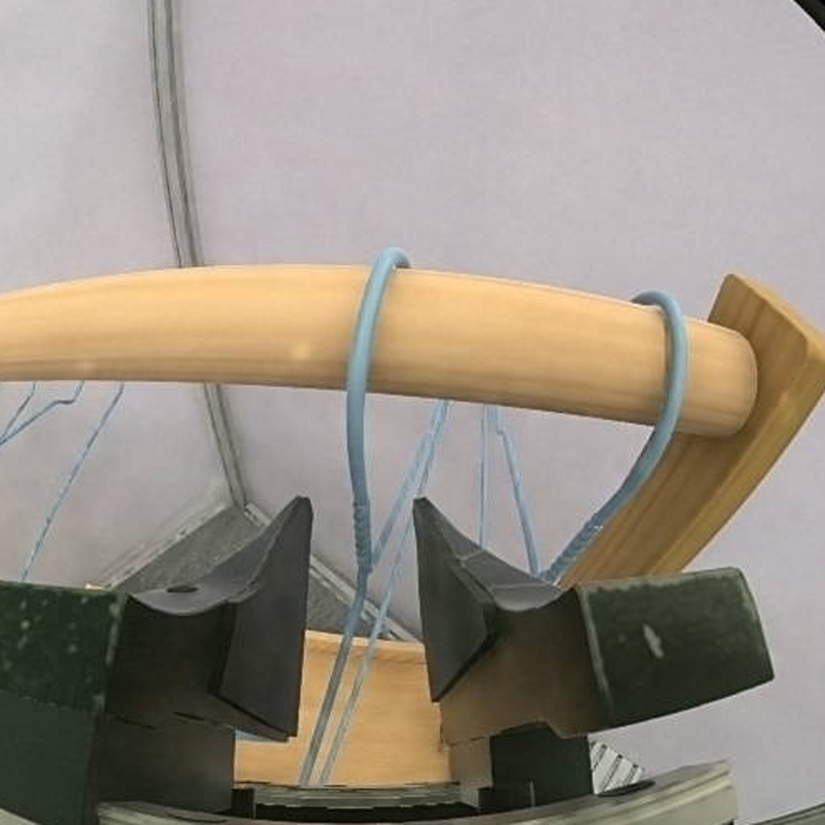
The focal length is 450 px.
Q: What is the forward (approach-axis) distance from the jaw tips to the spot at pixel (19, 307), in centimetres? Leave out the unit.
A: 1.5
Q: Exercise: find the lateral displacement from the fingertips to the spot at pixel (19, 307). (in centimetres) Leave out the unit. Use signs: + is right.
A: -9.3
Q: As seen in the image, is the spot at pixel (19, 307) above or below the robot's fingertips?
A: above
